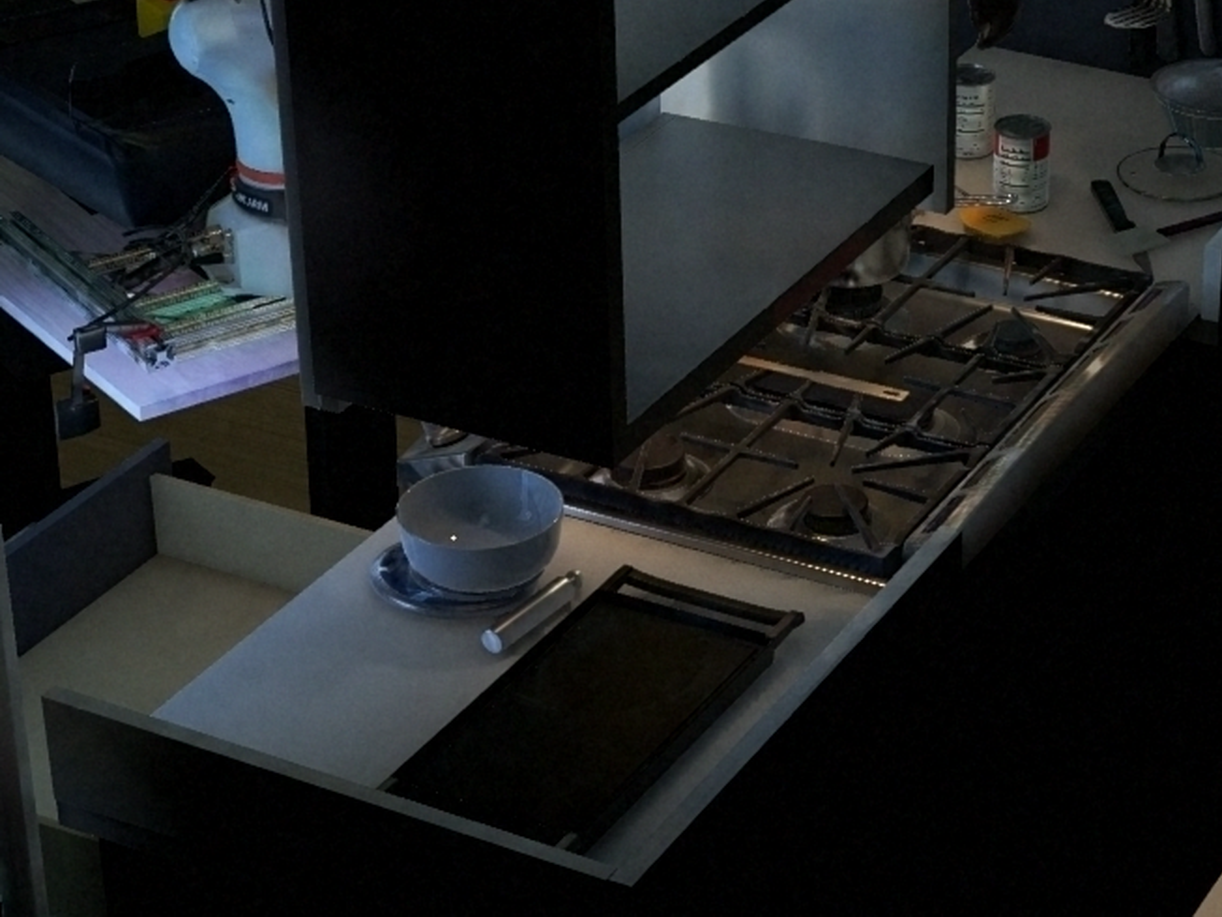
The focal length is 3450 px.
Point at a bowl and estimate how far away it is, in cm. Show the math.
Position in the image: (485, 519)
Endpoints: (399, 528), (560, 528)
Size in the image = 560 − 399 = 161 px
Real size ≈ 16.9 cm
Distance from the camera = focal length × real size / size in the image = 3450 × 16.9 / 161 = 362.1 cm
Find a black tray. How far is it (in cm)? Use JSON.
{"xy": [579, 740], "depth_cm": 342.8}
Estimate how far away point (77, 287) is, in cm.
425.7
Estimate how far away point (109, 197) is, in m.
4.379
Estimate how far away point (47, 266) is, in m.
4.307
